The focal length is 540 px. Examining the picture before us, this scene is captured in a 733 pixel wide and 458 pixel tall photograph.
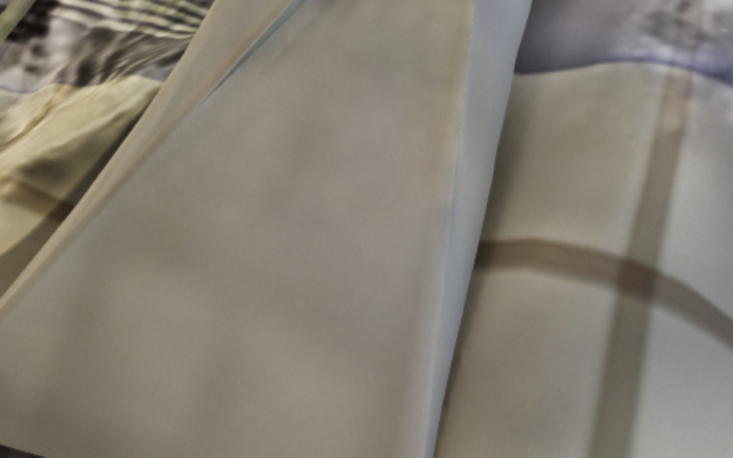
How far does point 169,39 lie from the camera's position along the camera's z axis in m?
0.340

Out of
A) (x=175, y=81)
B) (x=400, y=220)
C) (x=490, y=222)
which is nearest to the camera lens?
(x=400, y=220)

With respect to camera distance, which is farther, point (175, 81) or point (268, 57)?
point (175, 81)

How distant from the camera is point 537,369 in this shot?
0.378 ft

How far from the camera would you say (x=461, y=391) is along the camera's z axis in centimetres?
11.9

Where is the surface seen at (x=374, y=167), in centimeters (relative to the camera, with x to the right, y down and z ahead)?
(0.3, -1.5, 13.7)

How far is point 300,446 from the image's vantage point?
121 millimetres

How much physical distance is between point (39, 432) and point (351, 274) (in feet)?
0.322

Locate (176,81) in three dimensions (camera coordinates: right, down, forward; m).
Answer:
(-0.058, -0.046, 0.182)

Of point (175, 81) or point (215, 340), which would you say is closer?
point (215, 340)

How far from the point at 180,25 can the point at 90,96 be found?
8.2cm

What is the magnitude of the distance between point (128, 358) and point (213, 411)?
31mm

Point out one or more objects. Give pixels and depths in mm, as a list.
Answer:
- gray tapered panel (341, 33): 150 mm

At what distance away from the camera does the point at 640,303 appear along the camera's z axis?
0.400ft

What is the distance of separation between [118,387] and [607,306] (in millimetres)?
125

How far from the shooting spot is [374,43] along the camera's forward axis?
0.483 ft

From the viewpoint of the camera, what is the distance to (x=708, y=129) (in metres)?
0.153

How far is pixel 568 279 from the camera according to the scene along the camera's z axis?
12.7 cm
